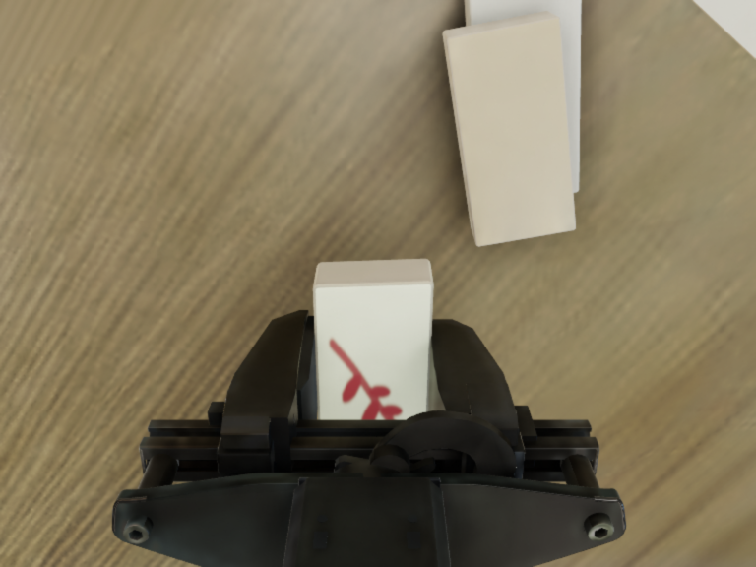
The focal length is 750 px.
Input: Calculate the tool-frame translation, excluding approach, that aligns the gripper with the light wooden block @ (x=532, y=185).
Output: Right 4.5 centimeters and up 4.0 centimeters.
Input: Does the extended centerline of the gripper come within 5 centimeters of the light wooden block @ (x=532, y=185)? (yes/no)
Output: No.
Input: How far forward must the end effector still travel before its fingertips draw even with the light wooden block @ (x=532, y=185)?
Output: Around 2.3 centimeters.
